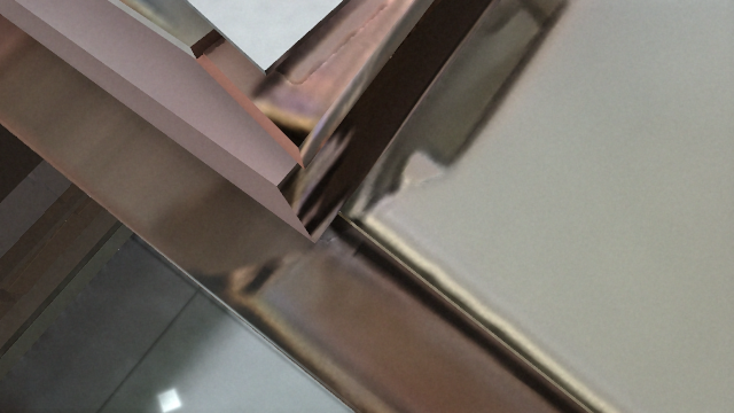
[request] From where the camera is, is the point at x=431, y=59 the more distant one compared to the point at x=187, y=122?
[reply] yes
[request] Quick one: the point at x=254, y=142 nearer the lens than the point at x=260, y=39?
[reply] no
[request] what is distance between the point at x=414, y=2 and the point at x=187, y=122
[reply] Close to 9.6 cm.
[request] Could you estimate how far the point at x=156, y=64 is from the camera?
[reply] 20.5 cm.
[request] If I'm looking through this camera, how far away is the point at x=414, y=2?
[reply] Estimated at 18.7 cm.
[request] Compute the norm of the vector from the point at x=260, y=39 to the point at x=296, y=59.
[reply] About 1.7 cm.
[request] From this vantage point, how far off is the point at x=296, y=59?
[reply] About 17.6 cm from the camera.
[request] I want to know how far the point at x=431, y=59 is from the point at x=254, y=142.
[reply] 9.4 cm or so.
